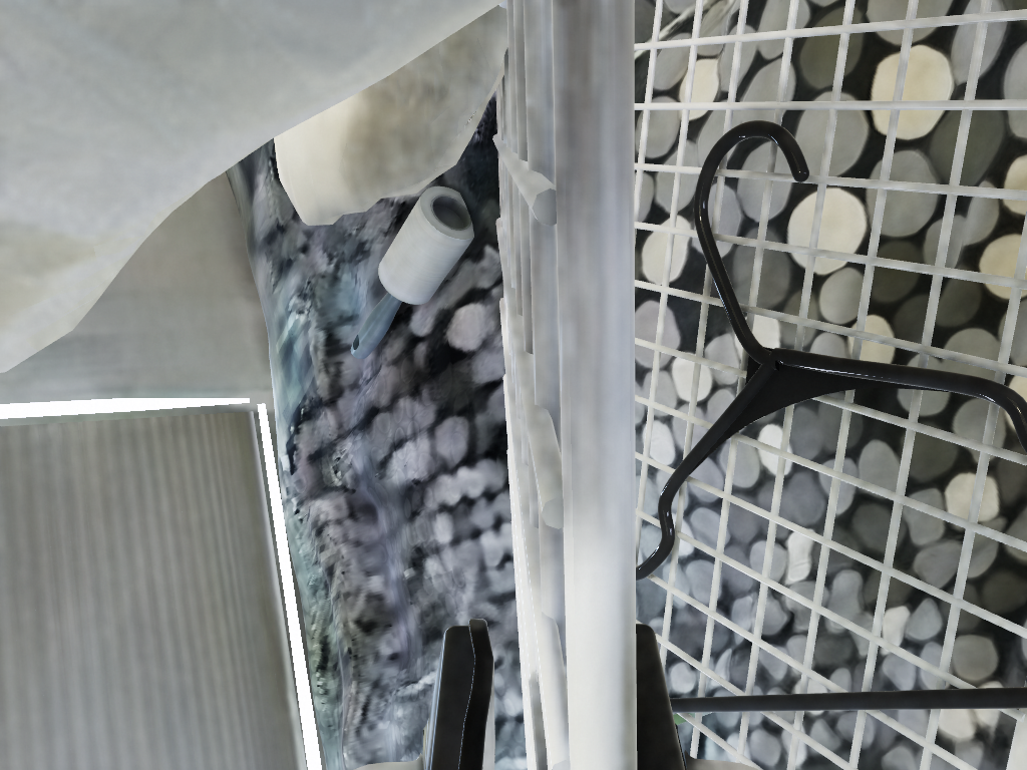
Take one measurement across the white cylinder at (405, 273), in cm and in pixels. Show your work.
Physical span ≈ 6.0 cm
Edge pixels: (382, 259), (435, 292)
Apparent span = √((435 - 382)² + (292 - 259)²) = 62 px
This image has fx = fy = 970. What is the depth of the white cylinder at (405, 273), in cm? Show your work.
Distance = focal length · physical span / apparent span = 970 · 6.0 / 62 = 93.9 cm
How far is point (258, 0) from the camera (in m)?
0.031
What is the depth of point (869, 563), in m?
0.354
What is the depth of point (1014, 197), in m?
0.302
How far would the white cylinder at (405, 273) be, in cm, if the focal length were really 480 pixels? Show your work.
Distance = focal length · physical span / apparent span = 480 · 6.0 / 62 = 46.5 cm
